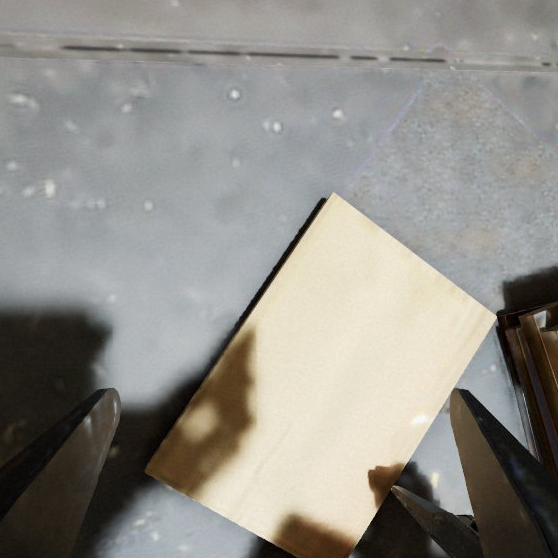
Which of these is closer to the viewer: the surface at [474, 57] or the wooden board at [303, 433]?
wooden board at [303, 433]
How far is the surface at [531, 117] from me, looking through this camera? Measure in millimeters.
304
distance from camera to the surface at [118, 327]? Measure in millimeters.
237
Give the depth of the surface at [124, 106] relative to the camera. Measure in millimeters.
257
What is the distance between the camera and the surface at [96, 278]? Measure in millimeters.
239
